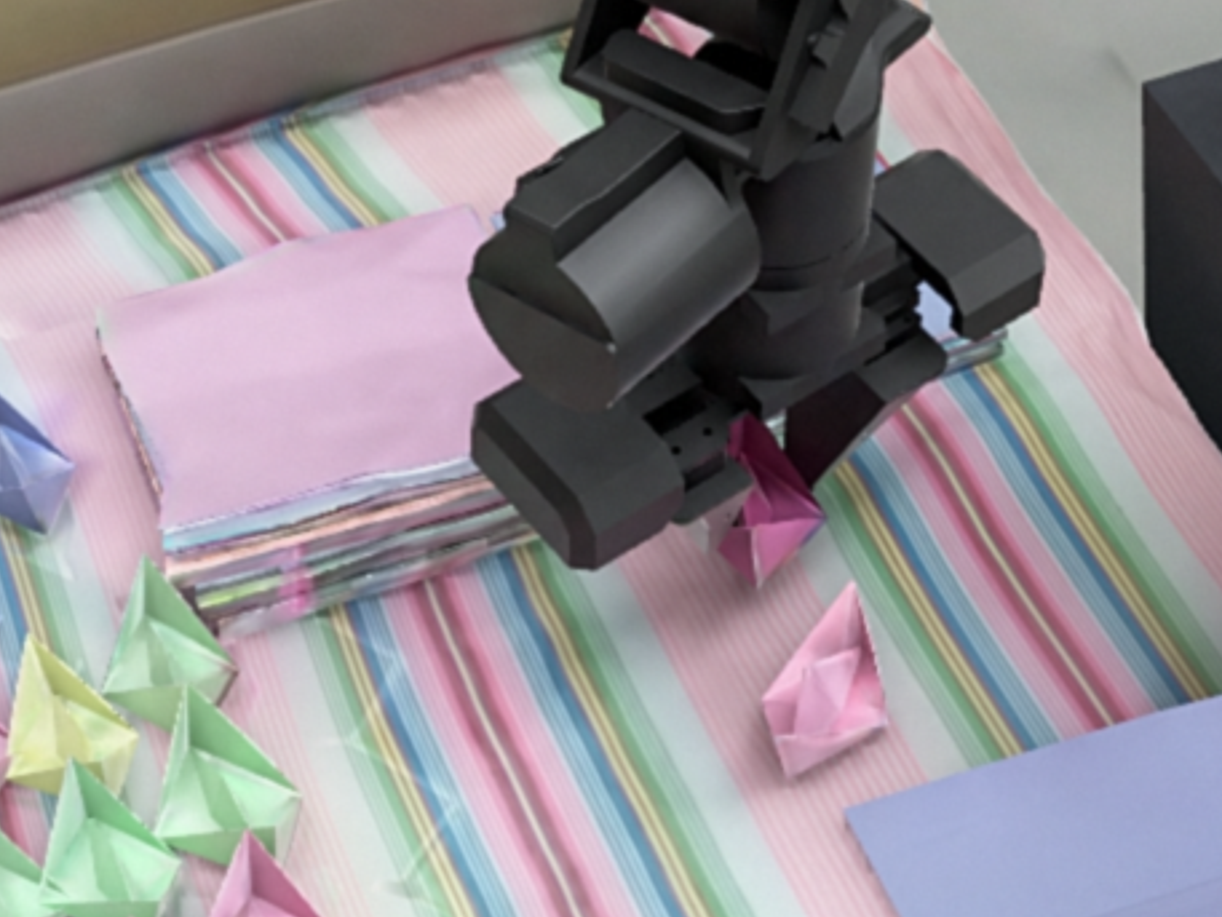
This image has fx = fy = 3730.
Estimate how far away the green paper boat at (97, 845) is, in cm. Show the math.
True span ≈ 4.1 cm
Endpoints: (53, 829), (176, 875)
Apparent span = sqrt((176 - 53)^2 + (875 - 829)^2) = 131 px
Distance from the camera = focal length * true span / apparent span = 3730 * 4.1 / 131 = 116.7 cm
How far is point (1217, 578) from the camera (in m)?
1.218
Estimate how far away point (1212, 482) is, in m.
1.255
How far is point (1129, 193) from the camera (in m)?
2.060
